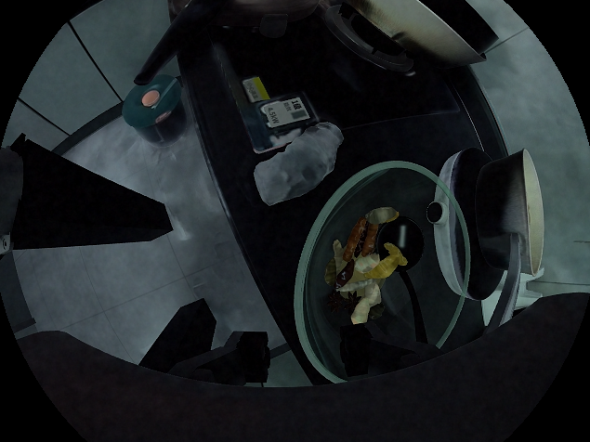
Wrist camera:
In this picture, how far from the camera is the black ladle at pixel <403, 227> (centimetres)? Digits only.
22.1
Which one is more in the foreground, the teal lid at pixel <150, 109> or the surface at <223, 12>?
surface at <223, 12>
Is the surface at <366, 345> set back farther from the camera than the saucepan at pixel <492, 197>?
no
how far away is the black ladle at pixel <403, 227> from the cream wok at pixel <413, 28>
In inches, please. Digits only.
10.4
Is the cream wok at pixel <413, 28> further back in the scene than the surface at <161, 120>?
no
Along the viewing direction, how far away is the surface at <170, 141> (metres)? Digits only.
0.864
